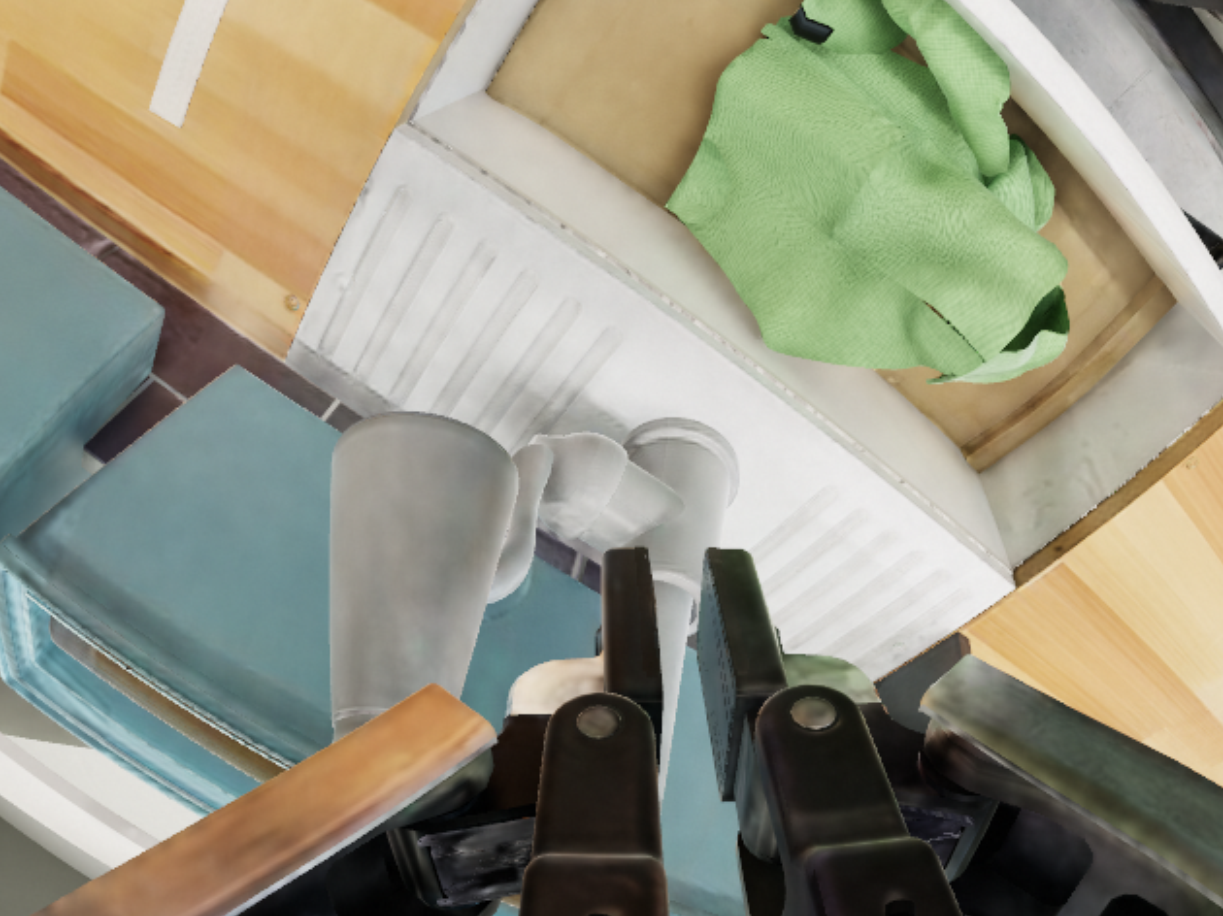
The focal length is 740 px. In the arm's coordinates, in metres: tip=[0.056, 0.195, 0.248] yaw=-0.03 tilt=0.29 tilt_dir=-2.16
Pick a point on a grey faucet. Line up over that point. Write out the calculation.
Grey faucet: at (451, 511)
Where the gripper would land: (719, 208)
Error right in the picture ≈ -0.040 m
Error up in the picture ≈ 0.009 m, ignoring height (the point only appears below the landing spot because of the viewpoint)
Picture right, in the arm's axes = (cos(yaw), sin(yaw)) = (cos(-0.03), sin(-0.03)) = (1.000, -0.030)
Picture up, in the arm's axes = (-sin(yaw), cos(yaw)) = (0.030, 1.000)
Move = error right * picture right + error up * picture up = -0.040 * (1.000, -0.030) + 0.009 * (0.030, 1.000) = (-0.040, 0.010) m
New position = tip + move = (0.056, 0.195) + (-0.040, 0.010) = (0.016, 0.205) m
Length of the move = sqrt((-0.040)^2 + 0.010^2) = 0.041 m
Lined up to begin with (within 0.02 m)? 0.041 >= 0.02, so no
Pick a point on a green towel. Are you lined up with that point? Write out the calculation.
Green towel: at (853, 226)
Where the gripper would land: (719, 208)
Error right in the picture ≈ 0.051 m
Error up in the picture ≈ 0.010 m, ignoring height (the point only appears below the landing spot because of the viewpoint)
Picture right, in the arm's axes = (cos(yaw), sin(yaw)) = (cos(-0.03), sin(-0.03)) = (1.000, -0.030)
Picture up, in the arm's axes = (-sin(yaw), cos(yaw)) = (0.030, 1.000)
Move = error right * picture right + error up * picture up = 0.051 * (1.000, -0.030) + 0.010 * (0.030, 1.000) = (0.051, 0.008) m
New position = tip + move = (0.056, 0.195) + (0.051, 0.008) = (0.107, 0.203) m
Length of the move = sqrt(0.051^2 + 0.008^2) = 0.052 m
Lined up (within 0.02 m)? 0.052 >= 0.02, so no
